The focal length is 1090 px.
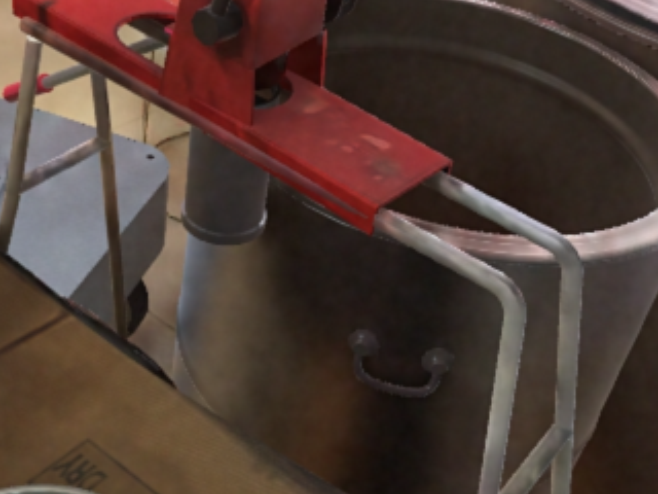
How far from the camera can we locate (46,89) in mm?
956

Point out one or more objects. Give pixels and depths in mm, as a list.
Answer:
- red noodle press [221,64]: 679 mm

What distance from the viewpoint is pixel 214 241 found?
2.537ft

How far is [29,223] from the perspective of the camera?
1503 mm

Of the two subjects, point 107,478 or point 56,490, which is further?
point 107,478

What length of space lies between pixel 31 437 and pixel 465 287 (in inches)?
14.49

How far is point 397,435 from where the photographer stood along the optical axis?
36.03 inches

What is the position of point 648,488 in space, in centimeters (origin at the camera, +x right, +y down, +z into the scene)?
(41.2, 31.2, 141.8)

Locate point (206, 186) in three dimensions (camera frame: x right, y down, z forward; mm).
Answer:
(-84, -42, 750)

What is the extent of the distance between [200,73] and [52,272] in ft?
2.629

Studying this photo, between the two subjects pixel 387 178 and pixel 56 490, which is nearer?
pixel 56 490

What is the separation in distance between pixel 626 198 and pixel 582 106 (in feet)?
0.346

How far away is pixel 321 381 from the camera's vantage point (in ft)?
2.964

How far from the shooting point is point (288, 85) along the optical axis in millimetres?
757

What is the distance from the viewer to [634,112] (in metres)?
1.069

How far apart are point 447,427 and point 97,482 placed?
42.2 centimetres

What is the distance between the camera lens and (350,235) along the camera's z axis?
2.676 feet

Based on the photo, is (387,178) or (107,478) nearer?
(107,478)
